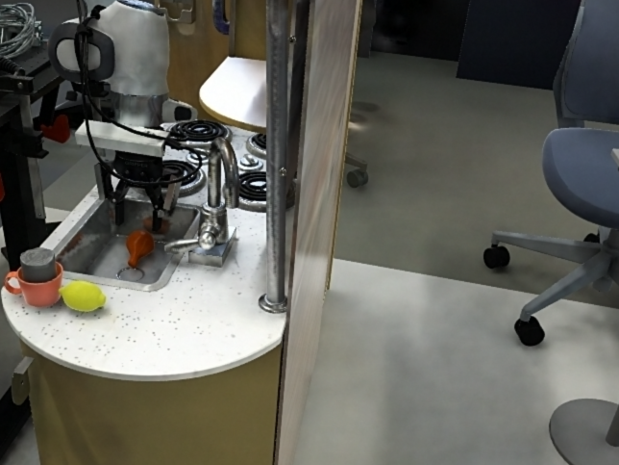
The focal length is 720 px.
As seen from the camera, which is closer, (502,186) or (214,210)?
(214,210)

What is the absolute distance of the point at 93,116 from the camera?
55.56 inches

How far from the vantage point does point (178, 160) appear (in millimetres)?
1287

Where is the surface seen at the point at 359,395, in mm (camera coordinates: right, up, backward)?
(112, -369, -1638)

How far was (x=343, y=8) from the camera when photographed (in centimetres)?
107.3

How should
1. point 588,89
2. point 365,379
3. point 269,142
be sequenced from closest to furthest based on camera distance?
point 269,142 → point 365,379 → point 588,89

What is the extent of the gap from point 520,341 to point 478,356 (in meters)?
0.14

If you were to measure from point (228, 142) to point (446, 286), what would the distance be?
1246 mm

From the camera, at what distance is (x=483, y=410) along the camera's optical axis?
1.63 meters

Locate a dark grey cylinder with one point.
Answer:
(45, 267)

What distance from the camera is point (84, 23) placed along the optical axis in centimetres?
100.1

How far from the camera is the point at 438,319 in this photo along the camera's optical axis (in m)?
1.91

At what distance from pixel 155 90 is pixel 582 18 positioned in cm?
121.5

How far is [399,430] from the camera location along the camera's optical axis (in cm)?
155.5

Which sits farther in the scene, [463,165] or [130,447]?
[463,165]

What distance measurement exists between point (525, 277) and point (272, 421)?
1.29 metres

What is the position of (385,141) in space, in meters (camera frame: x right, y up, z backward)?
(0.309, 0.372, -2.924)

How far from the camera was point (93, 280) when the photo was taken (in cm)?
97.7
